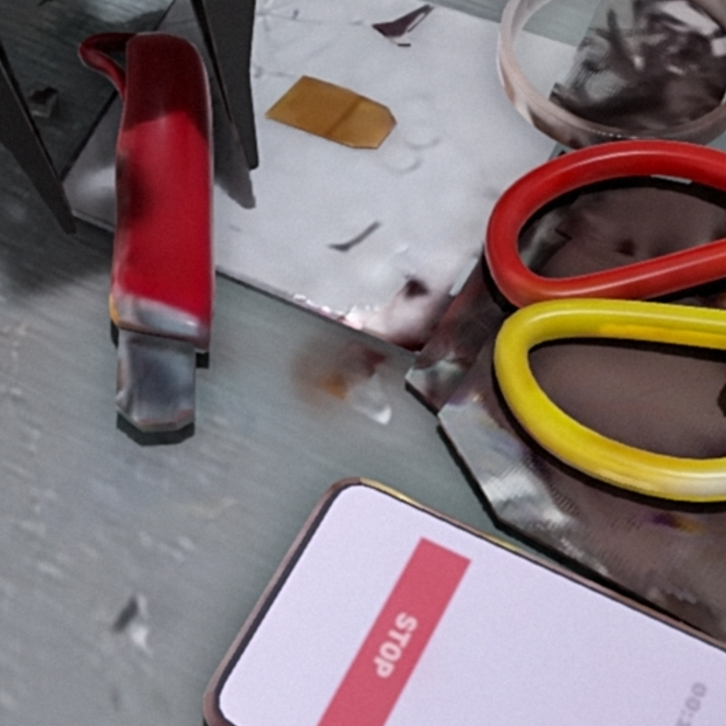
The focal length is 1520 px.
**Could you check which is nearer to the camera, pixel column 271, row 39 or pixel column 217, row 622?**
pixel column 217, row 622

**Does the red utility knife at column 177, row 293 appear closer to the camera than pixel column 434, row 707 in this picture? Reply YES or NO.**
NO

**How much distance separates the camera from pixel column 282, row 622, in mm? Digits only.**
397

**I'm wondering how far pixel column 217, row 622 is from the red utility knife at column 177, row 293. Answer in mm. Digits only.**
97

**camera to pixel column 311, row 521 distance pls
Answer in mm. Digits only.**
413

